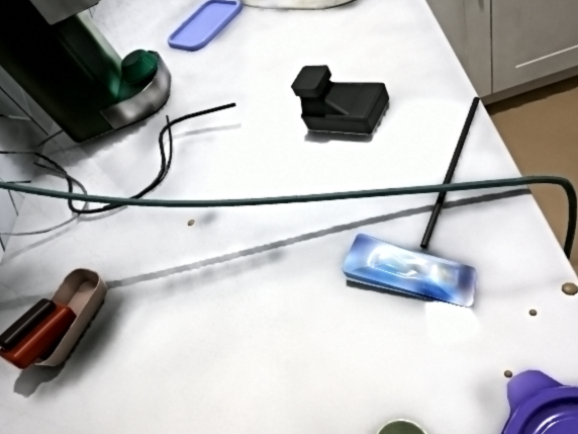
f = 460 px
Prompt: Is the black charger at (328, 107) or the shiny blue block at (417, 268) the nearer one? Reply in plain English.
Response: The shiny blue block is the nearer one.

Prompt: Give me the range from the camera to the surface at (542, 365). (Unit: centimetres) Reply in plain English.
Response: Approximately 32.8 cm.

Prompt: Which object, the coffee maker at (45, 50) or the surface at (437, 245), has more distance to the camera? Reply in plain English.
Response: It would be the coffee maker at (45, 50).

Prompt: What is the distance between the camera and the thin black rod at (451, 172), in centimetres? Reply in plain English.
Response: Its depth is about 45.8 cm.

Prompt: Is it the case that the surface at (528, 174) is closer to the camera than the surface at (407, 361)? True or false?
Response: false

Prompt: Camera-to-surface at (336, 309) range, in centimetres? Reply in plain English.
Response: Depth: 41.6 cm.

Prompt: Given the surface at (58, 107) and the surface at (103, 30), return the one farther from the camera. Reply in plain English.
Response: The surface at (103, 30) is further away.

